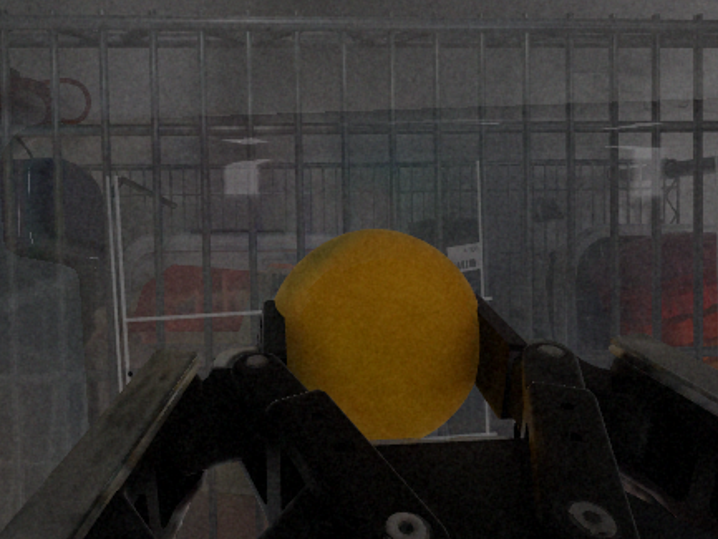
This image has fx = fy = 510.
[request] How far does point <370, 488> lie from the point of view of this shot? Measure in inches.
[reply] 3.1 inches
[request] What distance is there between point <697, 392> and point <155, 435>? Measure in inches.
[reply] 4.2 inches
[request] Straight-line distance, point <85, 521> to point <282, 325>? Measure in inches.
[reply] 2.9 inches
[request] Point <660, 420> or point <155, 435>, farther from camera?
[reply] Point <660, 420>
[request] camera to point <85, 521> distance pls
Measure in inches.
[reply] 2.8 inches
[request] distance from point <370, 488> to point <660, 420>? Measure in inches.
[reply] 3.2 inches
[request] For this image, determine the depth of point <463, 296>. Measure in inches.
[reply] 5.9 inches
